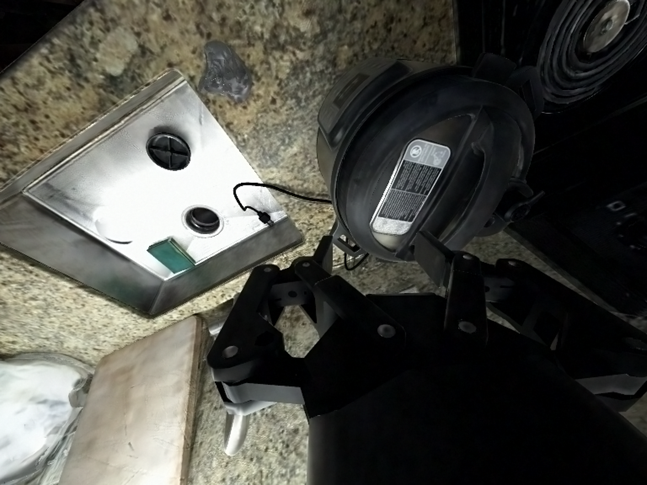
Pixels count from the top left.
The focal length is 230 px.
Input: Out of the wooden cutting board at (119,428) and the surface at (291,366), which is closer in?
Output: The surface at (291,366)
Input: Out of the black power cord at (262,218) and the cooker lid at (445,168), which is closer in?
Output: The cooker lid
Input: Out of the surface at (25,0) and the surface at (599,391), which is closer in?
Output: The surface at (599,391)
